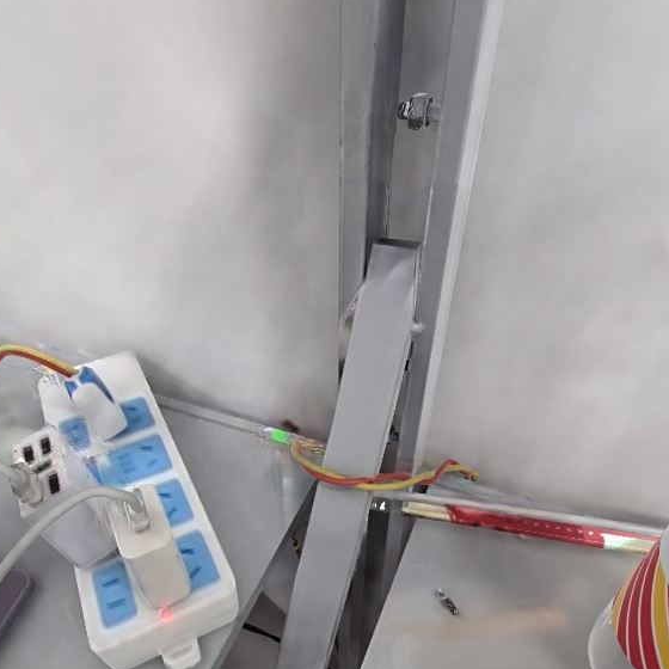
i need the depth for pixel (x=147, y=25)
Answer:
about 0.267 m
Please determine whether pixel (x=127, y=142) is closer to the camera than pixel (x=271, y=57).
Answer:
no
Between pixel (x=255, y=306) and pixel (x=522, y=384), what's closest to the camera?
Answer:
pixel (x=522, y=384)
Say how far pixel (x=255, y=306) is from pixel (x=56, y=579).
Answer:
about 0.202 m
